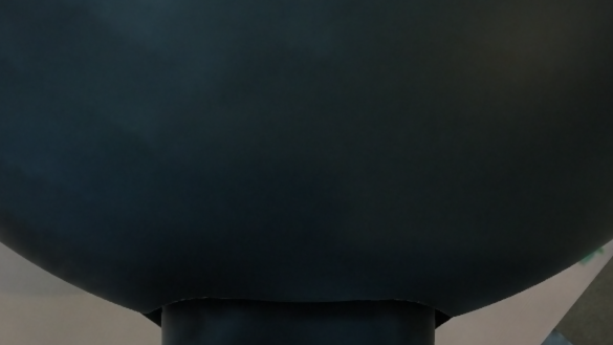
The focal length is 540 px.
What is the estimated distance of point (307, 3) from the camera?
4.0 cm

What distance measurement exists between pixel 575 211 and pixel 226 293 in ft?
0.110

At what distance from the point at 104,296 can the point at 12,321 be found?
0.302 meters

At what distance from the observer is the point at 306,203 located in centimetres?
4.5

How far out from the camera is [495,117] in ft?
0.144

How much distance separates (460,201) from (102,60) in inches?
1.24

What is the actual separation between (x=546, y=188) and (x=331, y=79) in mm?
22

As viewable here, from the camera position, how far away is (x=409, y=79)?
0.138ft

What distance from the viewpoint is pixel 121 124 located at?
0.043m

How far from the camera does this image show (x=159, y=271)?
5.1 cm

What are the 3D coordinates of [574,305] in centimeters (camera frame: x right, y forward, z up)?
(53.8, 111.2, -26.7)

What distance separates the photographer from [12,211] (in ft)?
0.167

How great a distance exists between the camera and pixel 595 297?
43.73 inches

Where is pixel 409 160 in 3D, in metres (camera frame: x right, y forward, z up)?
(0.008, 0.044, 0.001)

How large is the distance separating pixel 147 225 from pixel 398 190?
22mm

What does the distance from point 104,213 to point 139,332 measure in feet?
0.960

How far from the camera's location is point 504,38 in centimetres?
4.2

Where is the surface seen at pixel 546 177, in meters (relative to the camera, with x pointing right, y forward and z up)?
(0.021, 0.048, 0.000)
